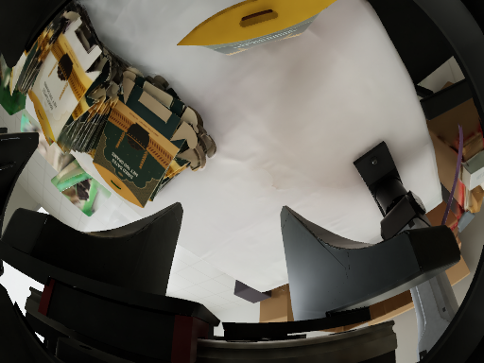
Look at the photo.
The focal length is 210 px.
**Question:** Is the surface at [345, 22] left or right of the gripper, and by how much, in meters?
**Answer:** That's 0.157 m to the right.

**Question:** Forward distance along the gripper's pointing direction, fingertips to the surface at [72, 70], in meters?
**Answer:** Approx. 0.192 m.

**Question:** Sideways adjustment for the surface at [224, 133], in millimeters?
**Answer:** Around 26 mm to the left.

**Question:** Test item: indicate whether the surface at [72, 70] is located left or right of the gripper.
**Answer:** Going by the photo, left.

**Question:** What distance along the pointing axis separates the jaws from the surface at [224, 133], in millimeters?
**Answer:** The surface at [224, 133] is 210 mm ahead.

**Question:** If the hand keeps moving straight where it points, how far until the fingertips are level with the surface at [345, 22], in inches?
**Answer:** Around 9.6 in to go.

